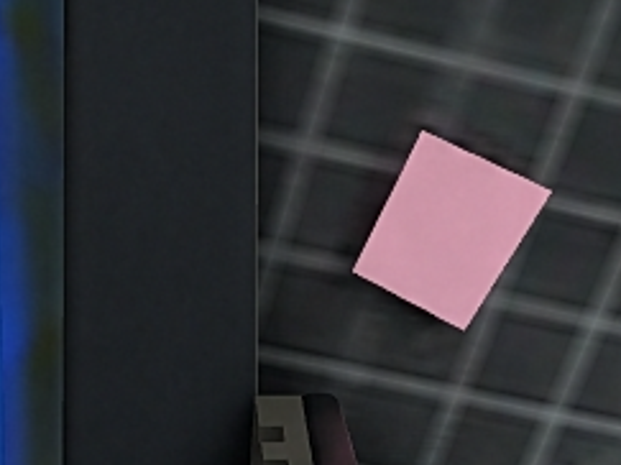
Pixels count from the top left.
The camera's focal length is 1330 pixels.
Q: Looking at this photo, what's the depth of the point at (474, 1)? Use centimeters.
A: 11.3
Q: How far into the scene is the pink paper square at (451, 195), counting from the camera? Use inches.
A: 4.6
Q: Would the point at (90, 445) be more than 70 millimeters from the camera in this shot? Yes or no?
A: Yes.
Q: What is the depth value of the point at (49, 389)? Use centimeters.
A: 11.3
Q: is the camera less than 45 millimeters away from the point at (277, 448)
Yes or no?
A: No.
